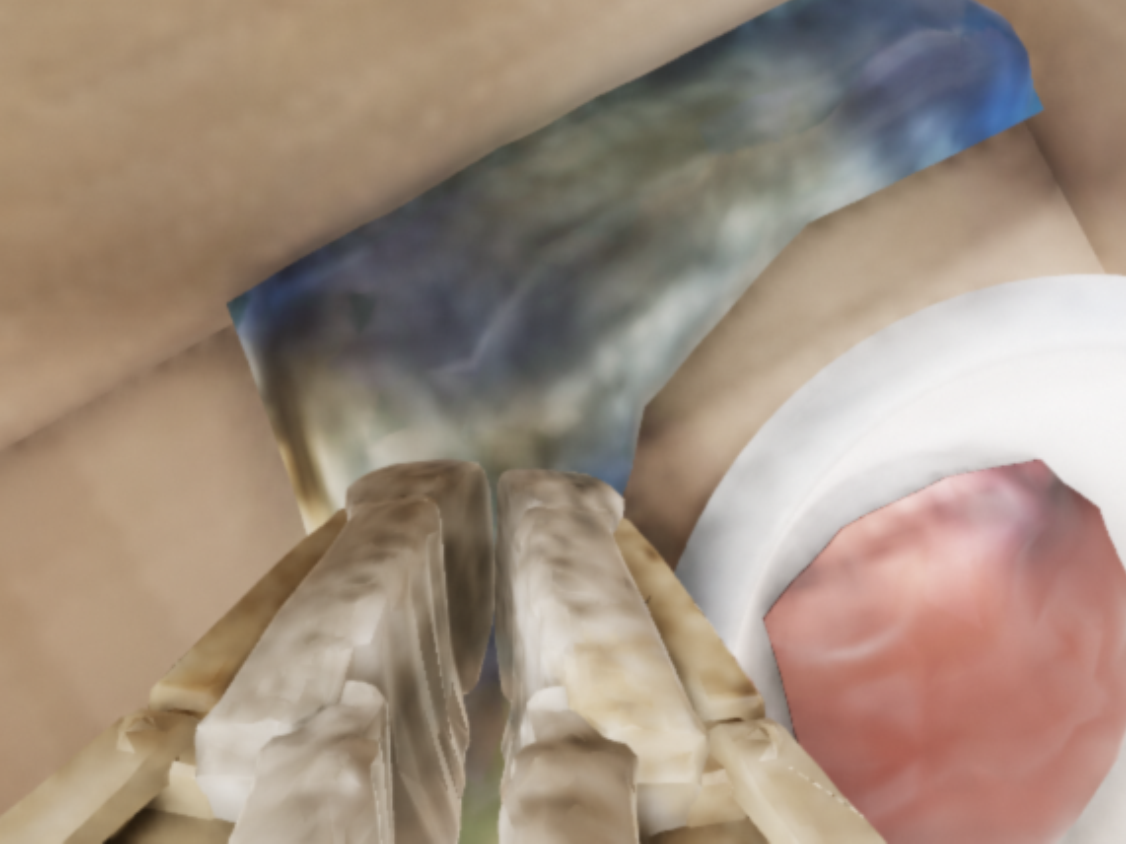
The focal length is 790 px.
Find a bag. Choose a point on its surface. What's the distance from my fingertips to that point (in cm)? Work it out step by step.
Where the fingertips would meet: at (495, 500), depth: about 10.8 cm
Bag: at (438, 298), depth: about 12.4 cm
Ahead = object depth - fingertip depth = 12.4 - 10.8 = 1.6 cm
Right of the fingertips: about -1.0 cm
Down from the fingertips: about -2.9 cm
Distance = sqrt(ahead^2 + right^2 + down^2) = sqrt(1.6^2 + (-1.0)^2 + (-2.9)^2) = 3.5 cm
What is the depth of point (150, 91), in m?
0.065
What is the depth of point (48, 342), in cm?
10.6
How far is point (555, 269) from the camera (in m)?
0.119
